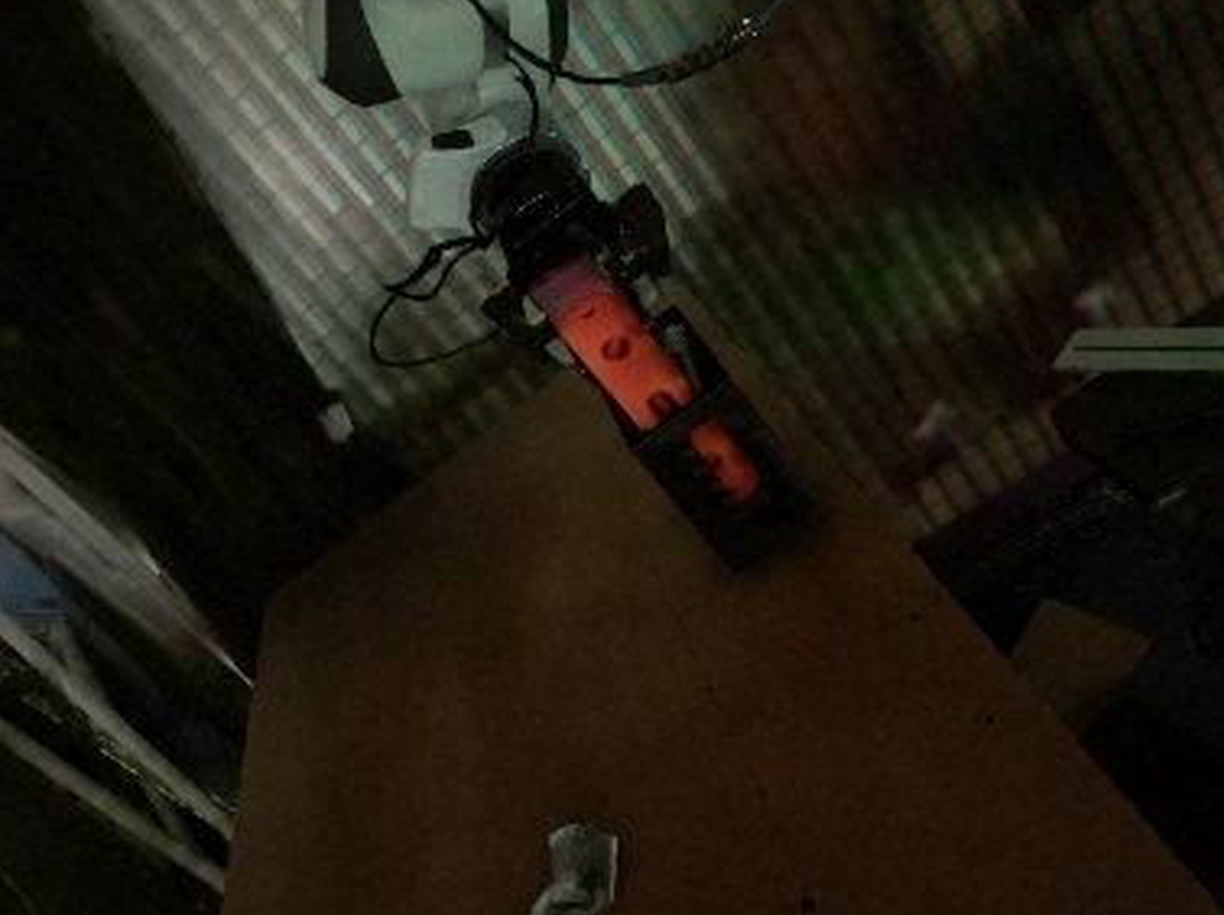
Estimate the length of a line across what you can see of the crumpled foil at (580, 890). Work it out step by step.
Physical size ≈ 4.1 cm
Endpoints: (548, 883), (613, 899)
Apparent size = √((613 - 548)² + (899 - 883)²) = 67 px
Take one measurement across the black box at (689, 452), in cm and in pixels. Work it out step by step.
Physical size ≈ 7.7 cm
Endpoints: (655, 479), (753, 406)
Apparent size = √((753 - 655)² + (479 - 406)²) = 122 px
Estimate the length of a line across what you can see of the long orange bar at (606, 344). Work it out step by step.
Physical size ≈ 4.1 cm
Endpoints: (584, 362), (639, 320)
Apparent size = √((639 - 584)² + (362 - 320)²) = 69 px
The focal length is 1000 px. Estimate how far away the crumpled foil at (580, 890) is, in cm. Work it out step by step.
Depth = focal length · physical size / apparent size = 1000 · 4.1 / 67 = 61.2 cm
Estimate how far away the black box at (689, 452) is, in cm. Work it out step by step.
Depth = focal length · physical size / apparent size = 1000 · 7.7 / 122 = 63.1 cm
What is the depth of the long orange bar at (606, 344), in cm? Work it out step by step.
Depth = focal length · physical size / apparent size = 1000 · 4.1 / 69 = 59.4 cm
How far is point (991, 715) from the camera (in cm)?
50.2
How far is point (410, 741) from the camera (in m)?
0.805
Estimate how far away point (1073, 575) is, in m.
1.517
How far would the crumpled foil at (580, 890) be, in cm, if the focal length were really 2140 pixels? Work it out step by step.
Depth = focal length · physical size / apparent size = 2140 · 4.1 / 67 = 131.0 cm
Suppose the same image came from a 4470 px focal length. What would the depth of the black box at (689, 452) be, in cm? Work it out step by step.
Depth = focal length · physical size / apparent size = 4470 · 7.7 / 122 = 282.1 cm
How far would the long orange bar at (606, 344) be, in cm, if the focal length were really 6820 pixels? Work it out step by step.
Depth = focal length · physical size / apparent size = 6820 · 4.1 / 69 = 405.2 cm
